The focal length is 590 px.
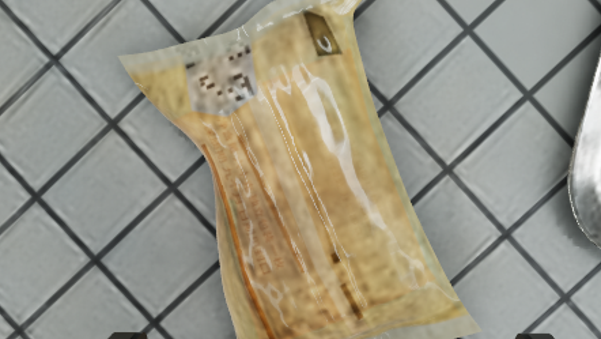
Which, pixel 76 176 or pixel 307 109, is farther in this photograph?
pixel 76 176

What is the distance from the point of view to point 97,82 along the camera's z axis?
0.258m

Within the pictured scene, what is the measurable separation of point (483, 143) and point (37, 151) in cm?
19.6

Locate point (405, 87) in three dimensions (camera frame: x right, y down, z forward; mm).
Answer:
(46, -36, 252)

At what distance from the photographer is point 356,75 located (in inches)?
8.89

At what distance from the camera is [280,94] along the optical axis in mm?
222

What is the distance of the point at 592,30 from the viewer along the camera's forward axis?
245mm

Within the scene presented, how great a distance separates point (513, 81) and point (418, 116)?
0.144 ft

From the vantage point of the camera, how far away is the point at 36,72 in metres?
0.259

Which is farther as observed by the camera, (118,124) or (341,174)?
(118,124)

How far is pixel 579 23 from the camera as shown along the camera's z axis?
0.803ft

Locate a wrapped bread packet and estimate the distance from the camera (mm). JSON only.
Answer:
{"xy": [286, 97], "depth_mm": 222}

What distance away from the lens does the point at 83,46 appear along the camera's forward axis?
257 millimetres

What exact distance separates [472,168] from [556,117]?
0.042m

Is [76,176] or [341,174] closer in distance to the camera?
[341,174]

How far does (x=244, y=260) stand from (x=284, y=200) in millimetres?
29

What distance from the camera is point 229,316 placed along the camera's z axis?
0.267m

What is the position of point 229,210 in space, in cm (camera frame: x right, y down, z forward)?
(-2.8, 1.6, 23.4)
